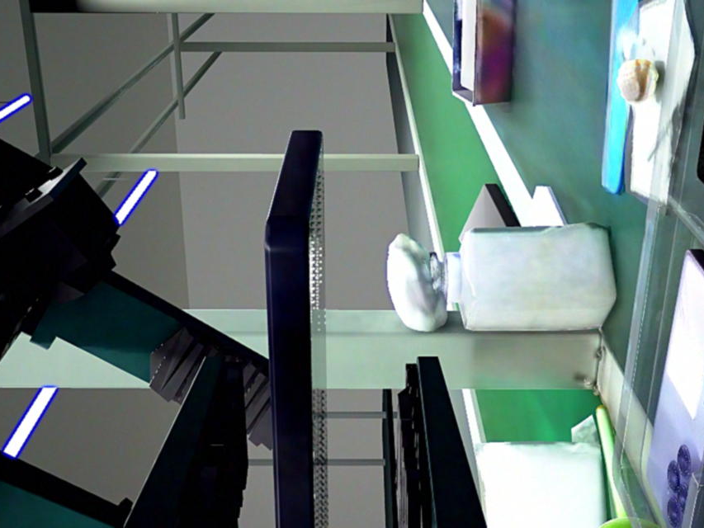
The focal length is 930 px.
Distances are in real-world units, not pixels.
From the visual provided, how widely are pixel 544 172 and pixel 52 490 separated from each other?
2.809 ft

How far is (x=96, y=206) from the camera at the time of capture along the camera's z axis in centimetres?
22.4

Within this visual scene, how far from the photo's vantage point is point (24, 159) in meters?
0.286

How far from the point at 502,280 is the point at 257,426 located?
447 mm

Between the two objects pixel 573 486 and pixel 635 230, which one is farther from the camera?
pixel 573 486

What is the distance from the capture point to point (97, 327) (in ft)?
0.915

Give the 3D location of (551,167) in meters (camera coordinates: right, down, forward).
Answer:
(0.206, -0.099, 0.954)

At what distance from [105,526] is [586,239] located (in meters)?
0.583

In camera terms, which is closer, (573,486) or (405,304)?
(405,304)

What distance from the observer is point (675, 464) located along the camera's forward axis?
537mm

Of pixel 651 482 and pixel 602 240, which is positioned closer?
pixel 651 482

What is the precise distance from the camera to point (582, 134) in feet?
2.696

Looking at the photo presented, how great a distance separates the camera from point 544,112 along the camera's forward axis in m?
0.993

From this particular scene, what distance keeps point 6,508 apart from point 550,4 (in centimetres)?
88.1

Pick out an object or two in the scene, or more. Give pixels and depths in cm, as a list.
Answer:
- phone (297, 454): 20.0 cm
- white wad (413, 309): 73.7 cm
- white bottle (495, 266): 71.5 cm

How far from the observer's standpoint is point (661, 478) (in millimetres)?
564

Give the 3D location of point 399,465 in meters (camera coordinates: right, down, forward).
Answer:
(0.008, 0.035, 0.159)

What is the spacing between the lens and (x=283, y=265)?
0.599 feet
